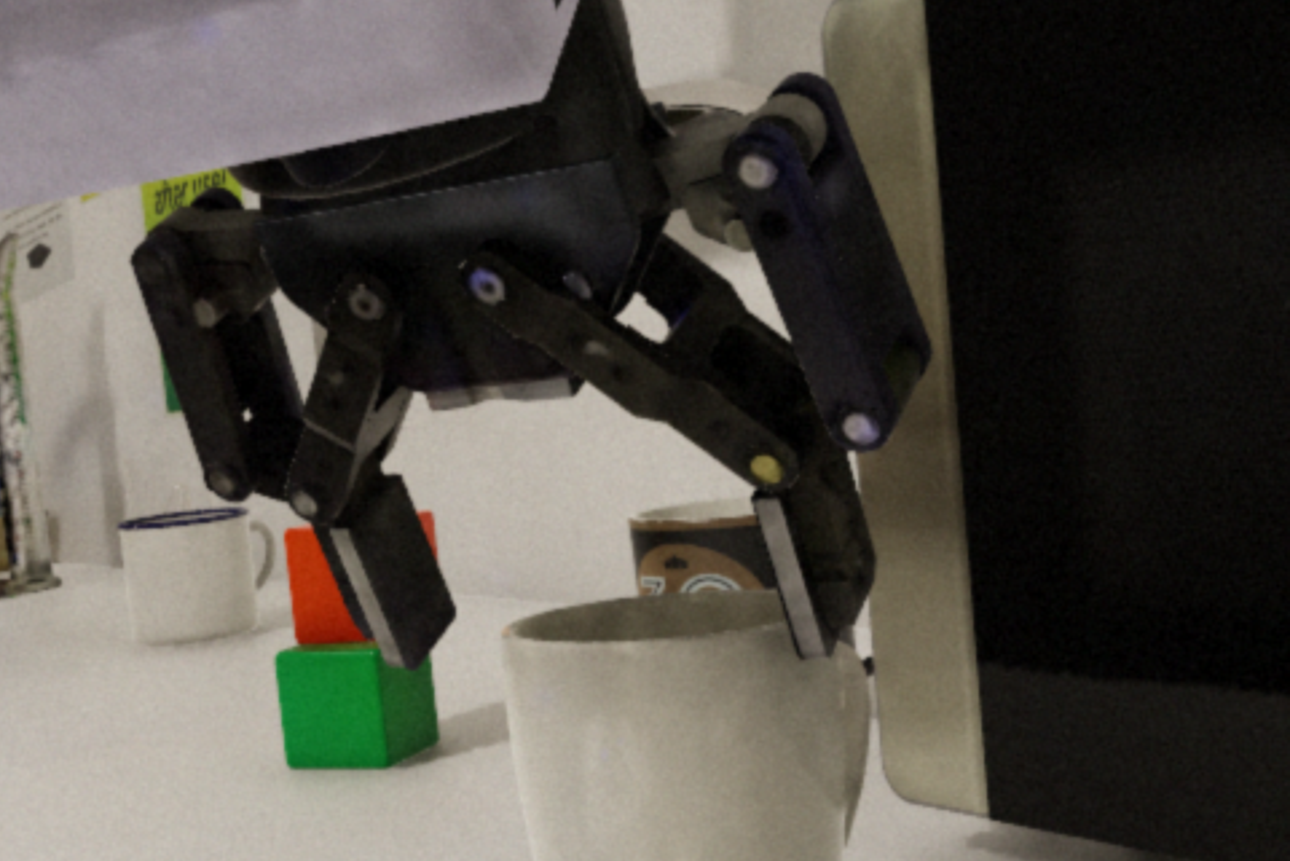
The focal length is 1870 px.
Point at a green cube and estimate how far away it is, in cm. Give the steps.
Pixel: (336, 704)
Edges: (279, 709), (436, 702)
Apparent size = sqrt((436 - 279)**2 + (709 - 702)**2) = 157 px
True size ~ 6.9 cm
Distance = focal length * true size / apparent size = 1870 * 6.9 / 157 = 82.2 cm
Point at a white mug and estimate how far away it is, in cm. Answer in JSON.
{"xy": [730, 856], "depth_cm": 36.5}
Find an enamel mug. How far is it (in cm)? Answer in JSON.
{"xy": [164, 591], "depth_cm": 121.8}
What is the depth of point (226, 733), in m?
0.889
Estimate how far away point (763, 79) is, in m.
0.876
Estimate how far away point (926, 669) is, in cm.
54.3
